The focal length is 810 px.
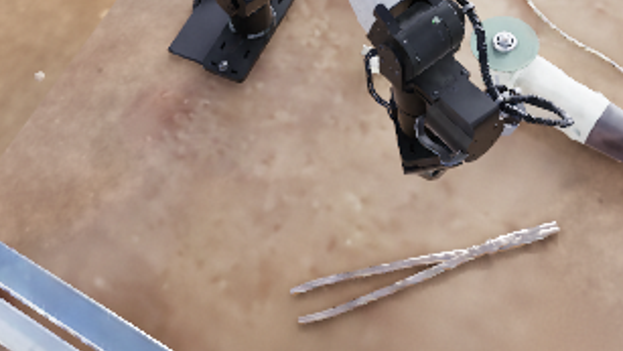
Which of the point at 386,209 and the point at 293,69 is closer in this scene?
the point at 386,209

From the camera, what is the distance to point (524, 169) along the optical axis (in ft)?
3.584

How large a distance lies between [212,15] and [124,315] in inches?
18.60

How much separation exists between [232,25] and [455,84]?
1.640ft

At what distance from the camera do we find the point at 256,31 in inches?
46.60

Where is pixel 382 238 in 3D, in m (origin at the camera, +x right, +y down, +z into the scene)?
(0.093, 0.082, 1.063)

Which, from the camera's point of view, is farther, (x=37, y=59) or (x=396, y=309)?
(x=37, y=59)

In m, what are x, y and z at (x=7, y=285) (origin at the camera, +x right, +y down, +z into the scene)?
(-0.341, 0.122, 0.922)

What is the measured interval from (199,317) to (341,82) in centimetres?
39.1

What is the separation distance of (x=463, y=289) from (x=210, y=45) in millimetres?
516

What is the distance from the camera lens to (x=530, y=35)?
3.555ft

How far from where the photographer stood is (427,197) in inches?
42.68

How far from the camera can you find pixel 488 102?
2.546ft

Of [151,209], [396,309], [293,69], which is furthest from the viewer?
[293,69]

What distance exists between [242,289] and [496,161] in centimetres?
38.2

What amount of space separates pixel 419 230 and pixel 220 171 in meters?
0.284

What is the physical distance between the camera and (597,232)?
1045 millimetres

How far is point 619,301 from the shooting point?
39.49 inches

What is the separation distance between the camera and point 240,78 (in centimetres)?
116.9

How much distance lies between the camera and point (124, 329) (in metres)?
0.889

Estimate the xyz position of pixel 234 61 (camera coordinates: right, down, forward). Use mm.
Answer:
(-113, -167, 1183)

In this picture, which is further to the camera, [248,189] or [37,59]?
[37,59]

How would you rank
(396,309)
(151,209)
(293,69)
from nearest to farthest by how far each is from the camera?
(396,309) < (151,209) < (293,69)
